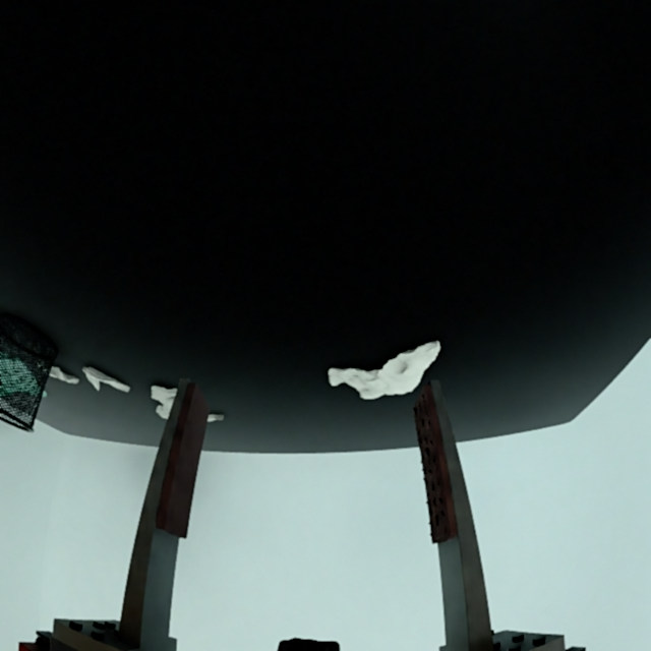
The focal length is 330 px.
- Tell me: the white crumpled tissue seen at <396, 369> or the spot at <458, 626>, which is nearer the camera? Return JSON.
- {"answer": "spot at <458, 626>"}
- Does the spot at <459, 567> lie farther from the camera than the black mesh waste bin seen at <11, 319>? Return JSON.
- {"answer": false}
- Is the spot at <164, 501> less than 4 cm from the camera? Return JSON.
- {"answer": false}
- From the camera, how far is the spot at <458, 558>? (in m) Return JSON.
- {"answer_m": 0.072}
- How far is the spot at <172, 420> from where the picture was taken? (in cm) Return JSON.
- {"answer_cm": 10.1}
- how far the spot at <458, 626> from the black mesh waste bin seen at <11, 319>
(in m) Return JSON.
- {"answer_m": 0.383}
